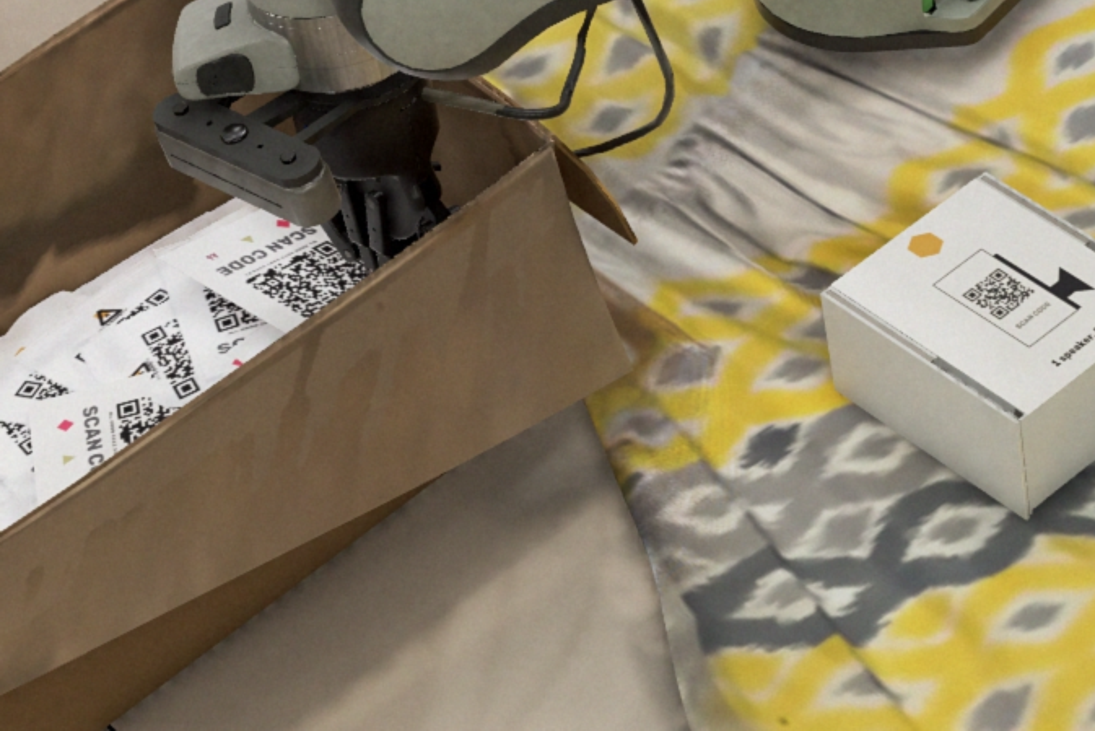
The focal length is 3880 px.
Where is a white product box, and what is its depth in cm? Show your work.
Position in the image: (1016, 318)
Endpoints: (927, 454), (1080, 229)
Apparent size = sqrt((1080 - 927)^2 + (454 - 229)^2) = 272 px
True size: about 14.5 cm
Distance from the camera = focal length * true size / apparent size = 3880 * 14.5 / 272 = 206.8 cm
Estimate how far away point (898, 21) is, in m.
2.27
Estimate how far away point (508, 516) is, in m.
2.08
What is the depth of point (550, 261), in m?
2.04
